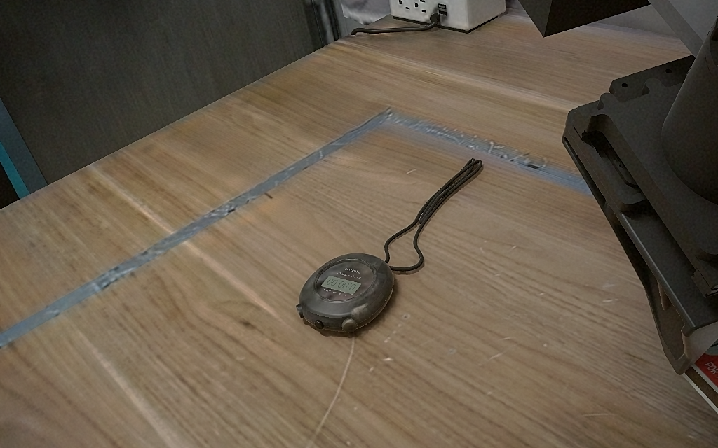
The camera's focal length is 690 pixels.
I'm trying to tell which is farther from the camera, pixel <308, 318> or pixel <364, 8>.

pixel <364, 8>

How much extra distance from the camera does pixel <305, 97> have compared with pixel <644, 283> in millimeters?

474 mm

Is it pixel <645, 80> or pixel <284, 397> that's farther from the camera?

pixel <284, 397>

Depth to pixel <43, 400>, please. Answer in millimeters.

467 mm

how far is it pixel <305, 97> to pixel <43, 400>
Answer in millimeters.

436 mm

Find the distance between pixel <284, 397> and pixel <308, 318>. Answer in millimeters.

59 mm

